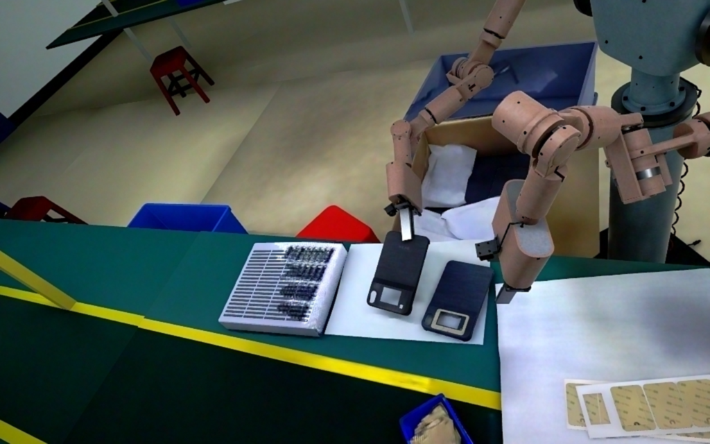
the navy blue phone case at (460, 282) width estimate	4.8 inches
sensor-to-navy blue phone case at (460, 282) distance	44.5 inches
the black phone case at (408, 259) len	7.2 inches
